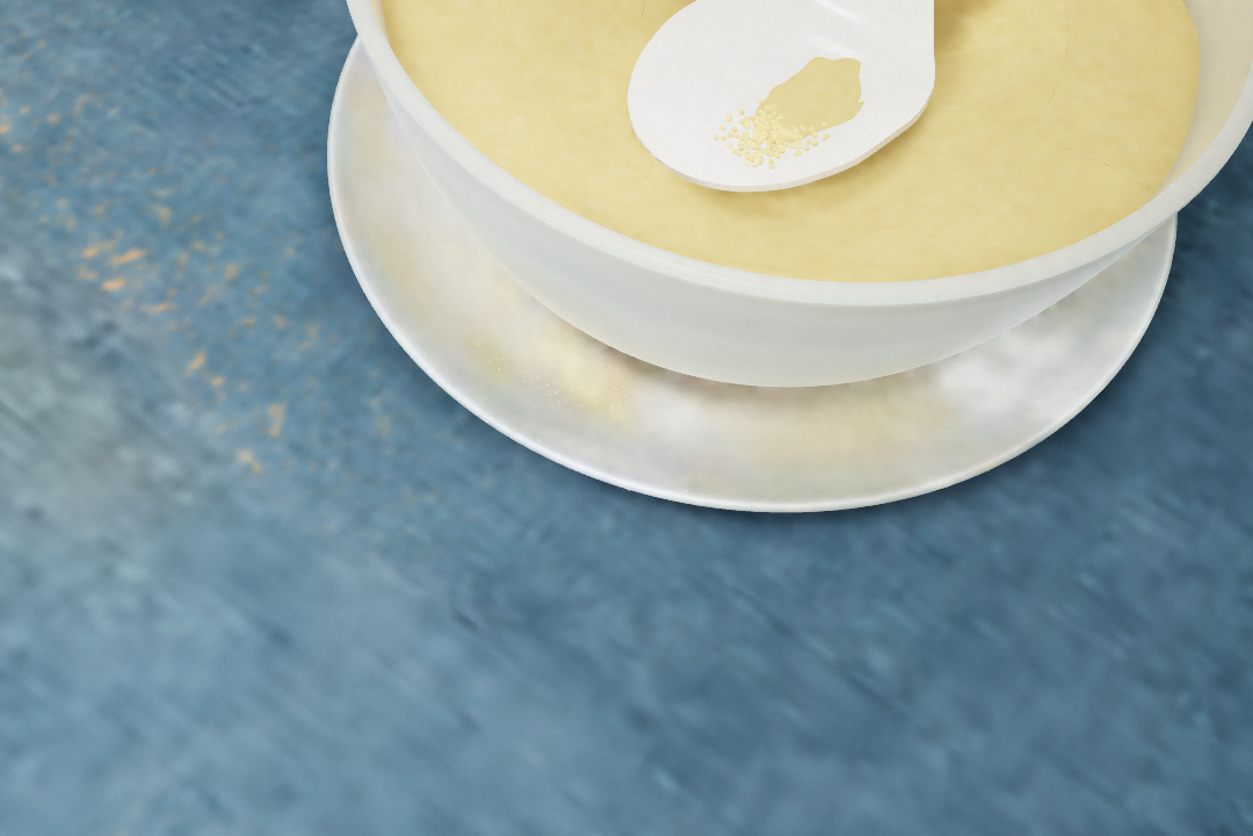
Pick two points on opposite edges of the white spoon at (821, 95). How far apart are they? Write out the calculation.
Physical span ≈ 3.9 cm
Opposite edges: (627, 95), (930, 95)
Span in pixels = 930 - 627 = 303 px
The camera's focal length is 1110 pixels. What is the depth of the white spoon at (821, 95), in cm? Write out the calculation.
Depth = focal length * physical span / span in pixels = 1110 * 3.9 / 303 = 14.3 cm
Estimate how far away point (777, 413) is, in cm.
17.1
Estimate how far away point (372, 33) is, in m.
0.128
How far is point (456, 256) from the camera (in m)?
0.182
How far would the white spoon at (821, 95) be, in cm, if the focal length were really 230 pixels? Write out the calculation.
Depth = focal length * physical span / span in pixels = 230 * 3.9 / 303 = 3.0 cm
